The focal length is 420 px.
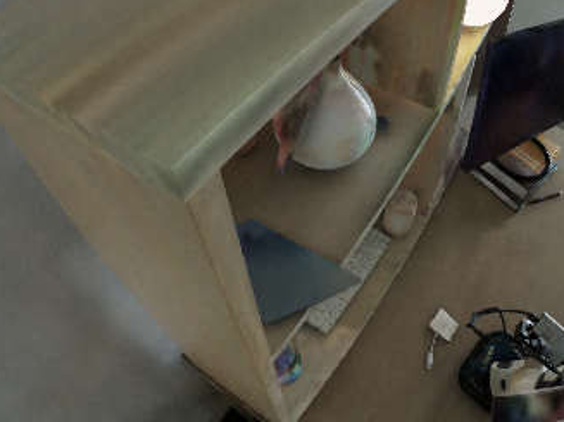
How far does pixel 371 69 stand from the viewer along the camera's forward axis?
532 millimetres

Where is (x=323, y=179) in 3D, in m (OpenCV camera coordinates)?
(0.046, -0.034, 0.459)

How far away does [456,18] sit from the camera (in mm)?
404

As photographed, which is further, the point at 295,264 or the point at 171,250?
the point at 295,264

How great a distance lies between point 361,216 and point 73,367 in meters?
0.467

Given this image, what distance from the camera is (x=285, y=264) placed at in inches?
15.48

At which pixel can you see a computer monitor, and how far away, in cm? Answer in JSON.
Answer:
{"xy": [523, 78], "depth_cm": 73.6}

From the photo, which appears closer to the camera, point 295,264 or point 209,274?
point 209,274

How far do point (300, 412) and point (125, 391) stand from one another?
1.111 ft

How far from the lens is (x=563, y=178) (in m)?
1.044

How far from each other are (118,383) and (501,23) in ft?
4.404

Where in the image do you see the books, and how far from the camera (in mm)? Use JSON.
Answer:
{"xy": [509, 198], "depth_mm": 985}

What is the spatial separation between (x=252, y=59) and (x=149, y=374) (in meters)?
0.754

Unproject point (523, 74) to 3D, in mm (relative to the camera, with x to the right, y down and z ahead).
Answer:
(500, -276, 728)

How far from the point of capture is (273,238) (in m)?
0.413

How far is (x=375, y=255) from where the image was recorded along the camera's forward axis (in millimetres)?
919

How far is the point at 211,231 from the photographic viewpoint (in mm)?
155

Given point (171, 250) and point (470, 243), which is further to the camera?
point (470, 243)

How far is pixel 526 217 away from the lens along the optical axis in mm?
976
